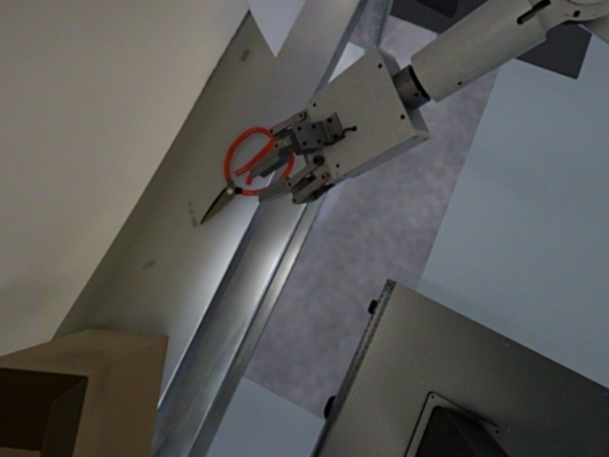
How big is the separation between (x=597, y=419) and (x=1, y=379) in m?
1.105

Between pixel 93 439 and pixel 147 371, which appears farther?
pixel 147 371

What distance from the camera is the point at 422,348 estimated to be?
831 mm

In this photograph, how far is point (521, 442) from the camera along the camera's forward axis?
31.45 inches

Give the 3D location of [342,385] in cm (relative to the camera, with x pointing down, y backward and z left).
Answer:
(41.9, -96.1, -11.3)

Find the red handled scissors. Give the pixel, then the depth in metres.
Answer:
[227, 193], 0.437 metres

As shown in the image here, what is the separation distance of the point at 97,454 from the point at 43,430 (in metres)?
0.072

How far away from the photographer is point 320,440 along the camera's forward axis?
93.4 cm

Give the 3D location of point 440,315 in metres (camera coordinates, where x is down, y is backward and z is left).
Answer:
(0.208, -0.832, -0.350)

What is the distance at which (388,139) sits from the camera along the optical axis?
0.876 feet

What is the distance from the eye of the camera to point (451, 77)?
8.96 inches

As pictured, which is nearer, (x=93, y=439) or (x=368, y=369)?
(x=93, y=439)

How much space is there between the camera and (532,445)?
2.613 feet

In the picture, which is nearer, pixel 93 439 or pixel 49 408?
pixel 49 408

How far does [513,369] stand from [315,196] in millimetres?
760

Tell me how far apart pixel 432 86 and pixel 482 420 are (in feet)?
2.780

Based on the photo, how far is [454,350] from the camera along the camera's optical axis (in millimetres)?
824

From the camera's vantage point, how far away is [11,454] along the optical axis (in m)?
0.363
